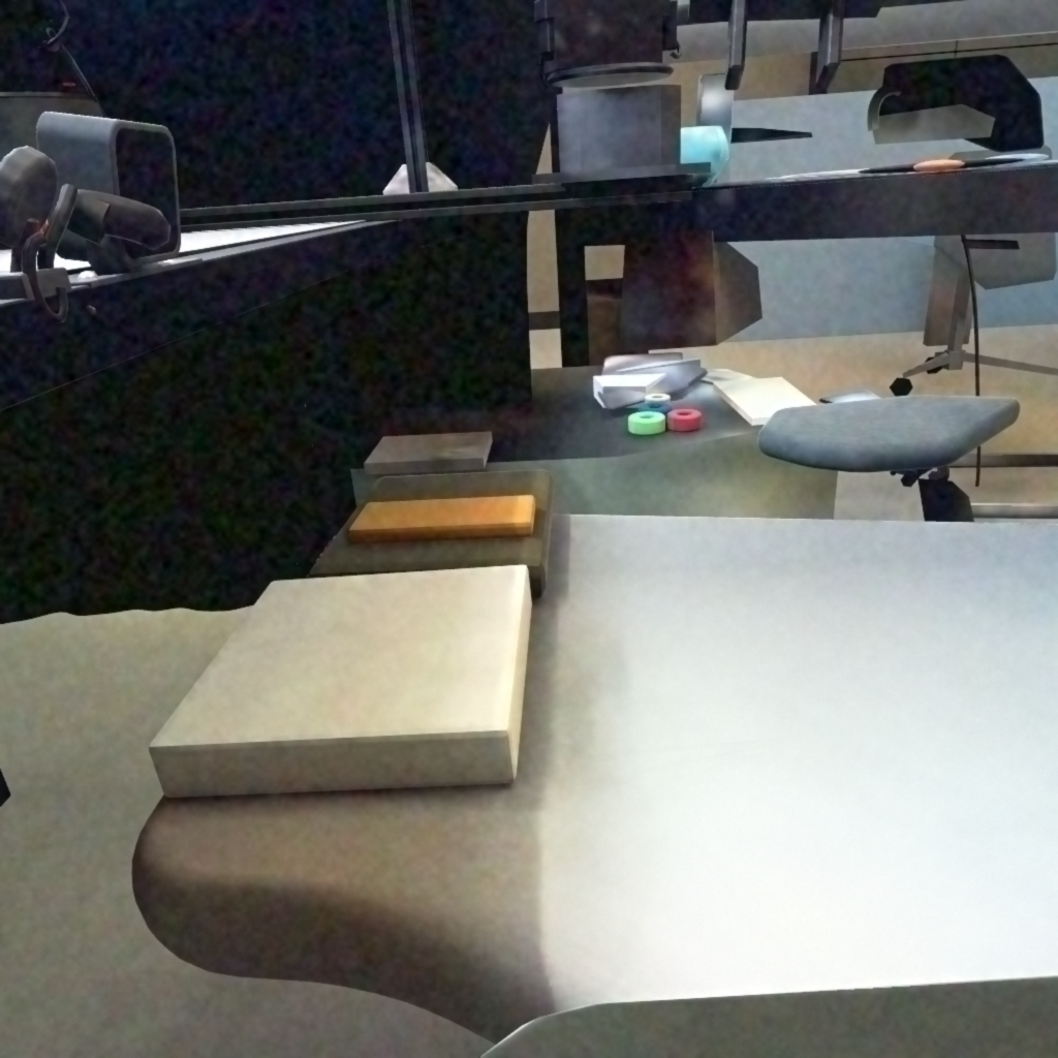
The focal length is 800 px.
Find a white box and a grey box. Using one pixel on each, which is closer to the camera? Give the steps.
White box: pixel (340, 685), depth ≈ 37.8 cm
Grey box: pixel (418, 459), depth ≈ 75.0 cm
Compare the depths: 37.8 < 75.0
Answer: white box
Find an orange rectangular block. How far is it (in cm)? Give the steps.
Pixel: (515, 524)
Edges: (352, 523), (534, 515)
Size in the image = √((534 − 352)² + (523 − 515)²) = 182 px
Physical size ≈ 12.2 cm
Distance from the camera = focal length × physical size ÷ size in the image = 800 × 12.2 ÷ 182 = 53.6 cm
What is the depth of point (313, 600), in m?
0.462
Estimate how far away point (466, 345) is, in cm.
93.8
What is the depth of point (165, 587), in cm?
112.1
